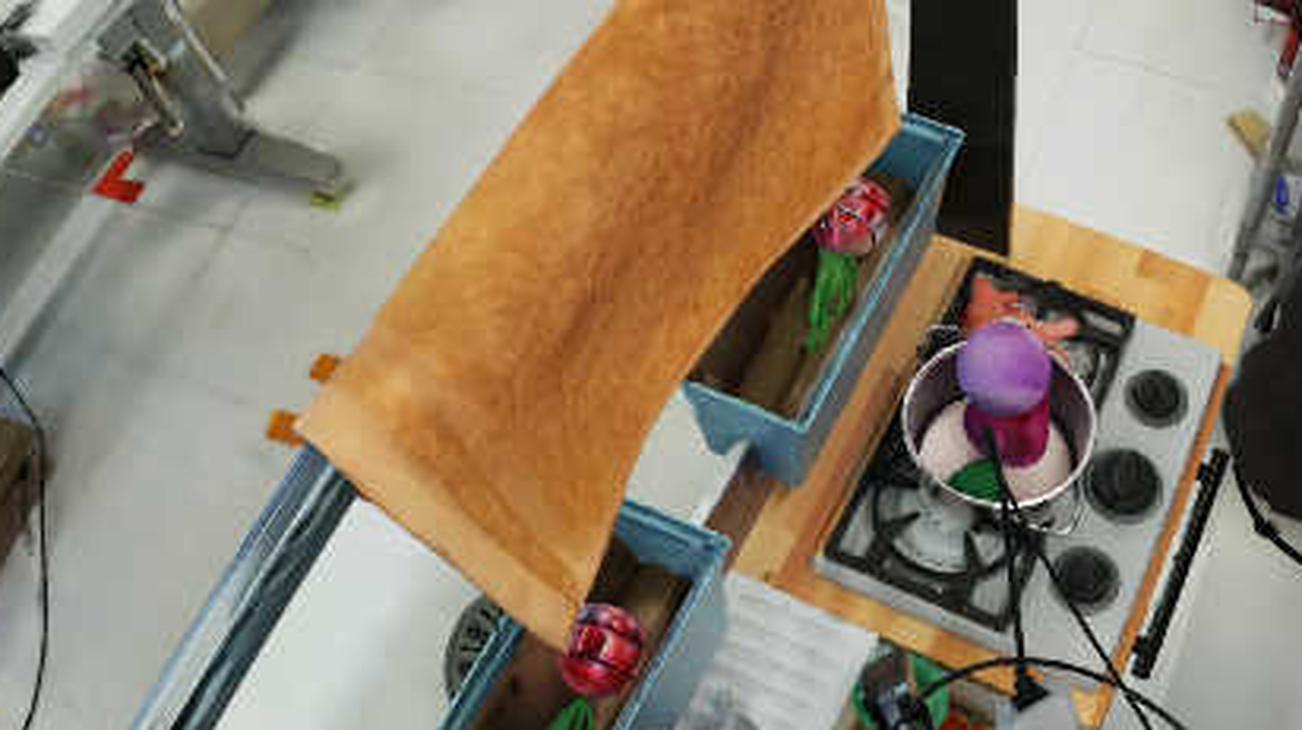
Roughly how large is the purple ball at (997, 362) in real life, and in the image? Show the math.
True span ≈ 6.0 cm
Edge pixels: (970, 335), (1036, 400)
Apparent span = sqrt((1036 - 970)^2 + (400 - 335)^2) = 93 px
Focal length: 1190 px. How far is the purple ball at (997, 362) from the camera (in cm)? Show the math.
Distance = focal length * true span / apparent span = 1190 * 6.0 / 93 = 76.8 cm
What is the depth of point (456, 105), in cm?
189.5
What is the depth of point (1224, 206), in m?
1.612
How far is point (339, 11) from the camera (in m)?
2.066
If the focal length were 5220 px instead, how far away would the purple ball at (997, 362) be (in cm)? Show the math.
Distance = focal length * true span / apparent span = 5220 * 6.0 / 93 = 336.8 cm
